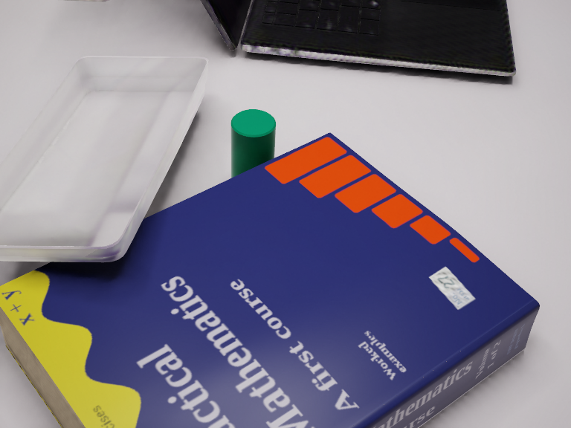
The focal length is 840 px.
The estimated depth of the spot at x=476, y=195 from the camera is 59 cm.
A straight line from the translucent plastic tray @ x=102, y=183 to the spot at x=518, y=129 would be 32 cm long.
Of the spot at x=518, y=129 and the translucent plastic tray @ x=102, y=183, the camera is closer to the translucent plastic tray @ x=102, y=183.
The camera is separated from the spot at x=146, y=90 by 64 cm.
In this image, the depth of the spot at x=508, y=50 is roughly 71 cm.
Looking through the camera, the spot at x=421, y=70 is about 70 cm away.
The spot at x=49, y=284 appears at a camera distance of 45 cm.
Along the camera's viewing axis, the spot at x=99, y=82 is 65 cm out.
